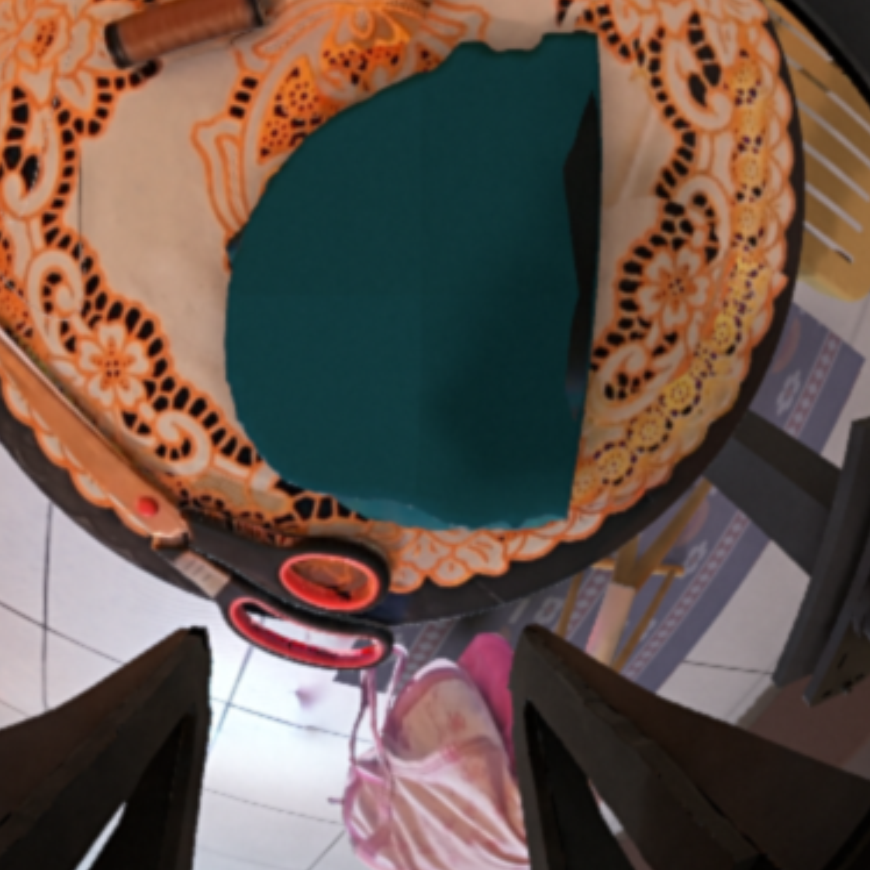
Looking at the image, is the small brown thread spool @ [184, 26] situated on the gripper's left or right?
Left.
What move do the gripper fingers need, in their own frame, to reach the teal fabric @ [412, 247]?
Right: 2 centimeters; up: 6 centimeters; forward: 13 centimeters.
Is my hand nearer to the pink garment @ [443, 806] or to the point at [457, 196]?
The point at [457, 196].
up or down, tool frame, gripper line to the small brown thread spool @ [184, 26], how far
Up: 14 centimeters.
